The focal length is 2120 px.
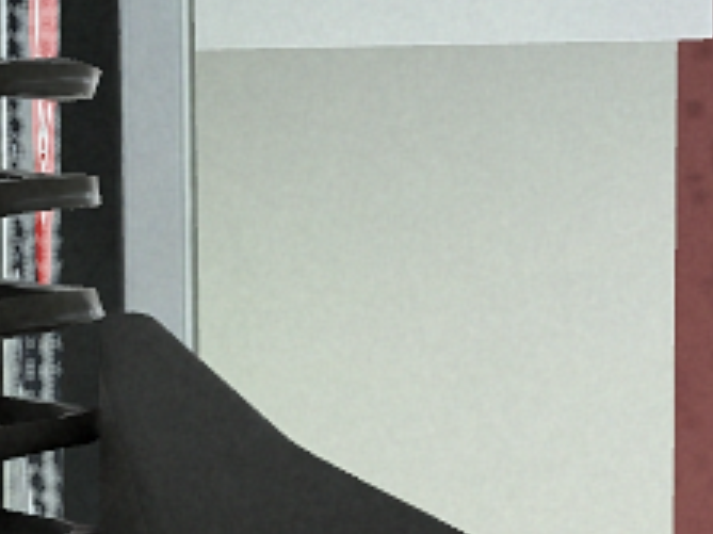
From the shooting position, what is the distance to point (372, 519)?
76mm

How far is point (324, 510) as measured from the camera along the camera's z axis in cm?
7.8

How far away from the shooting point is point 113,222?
0.51 metres

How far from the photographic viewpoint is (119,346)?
0.11m

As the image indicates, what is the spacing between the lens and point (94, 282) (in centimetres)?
50.9

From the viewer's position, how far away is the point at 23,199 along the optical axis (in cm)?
10.4
